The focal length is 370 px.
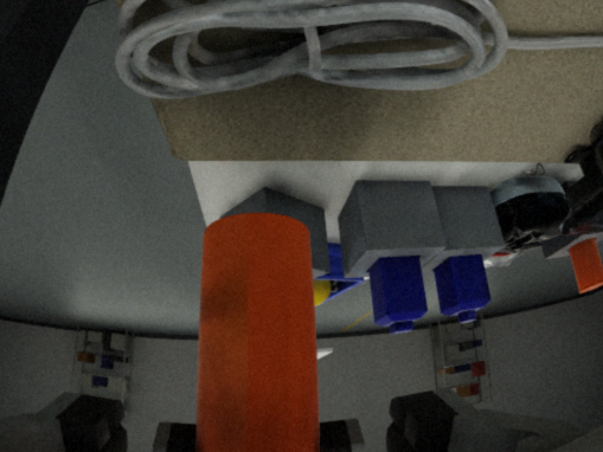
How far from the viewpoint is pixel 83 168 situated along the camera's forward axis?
1.58 m

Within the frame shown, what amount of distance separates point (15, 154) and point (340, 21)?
0.54 m

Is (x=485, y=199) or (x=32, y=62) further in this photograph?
(x=32, y=62)

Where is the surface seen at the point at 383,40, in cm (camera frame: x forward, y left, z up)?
(18.3, -4.7, 9.8)

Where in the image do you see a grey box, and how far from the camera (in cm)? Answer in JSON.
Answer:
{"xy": [366, 223], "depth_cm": 37.2}

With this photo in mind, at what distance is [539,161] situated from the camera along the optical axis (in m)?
0.31

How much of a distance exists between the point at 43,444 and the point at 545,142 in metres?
0.37

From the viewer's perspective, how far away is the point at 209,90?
0.577ft

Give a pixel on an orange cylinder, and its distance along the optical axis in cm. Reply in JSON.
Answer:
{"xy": [249, 362], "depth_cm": 11.6}

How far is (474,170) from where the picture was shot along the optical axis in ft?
1.30

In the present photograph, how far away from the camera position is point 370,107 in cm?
23.3

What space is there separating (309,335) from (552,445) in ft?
0.30

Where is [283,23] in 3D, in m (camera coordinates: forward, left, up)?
(0.133, 0.005, 0.080)

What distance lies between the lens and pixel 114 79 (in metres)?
1.11

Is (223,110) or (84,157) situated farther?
(84,157)

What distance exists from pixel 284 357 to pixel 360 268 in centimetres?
29.7

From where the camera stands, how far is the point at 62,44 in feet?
1.79

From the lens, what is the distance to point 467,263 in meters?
0.41

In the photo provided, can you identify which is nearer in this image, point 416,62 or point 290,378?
point 290,378
